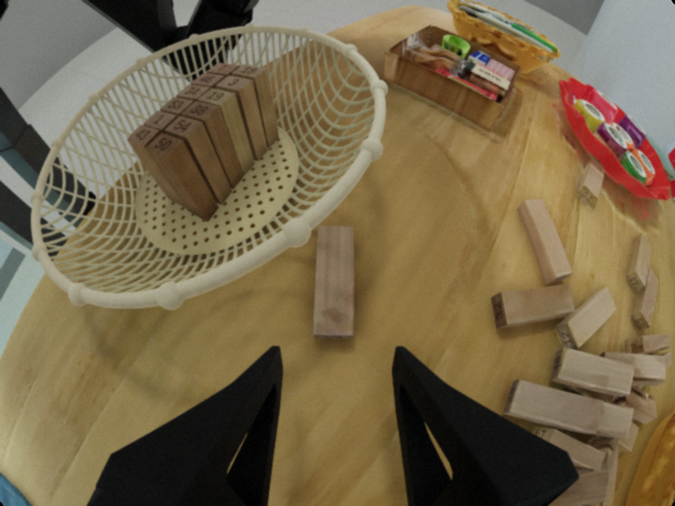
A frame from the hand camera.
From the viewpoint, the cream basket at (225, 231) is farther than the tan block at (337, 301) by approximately 1 in.
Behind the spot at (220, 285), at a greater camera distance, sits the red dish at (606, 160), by 4 in.
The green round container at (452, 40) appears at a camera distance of 11 in.
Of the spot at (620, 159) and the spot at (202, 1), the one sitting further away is the spot at (202, 1).
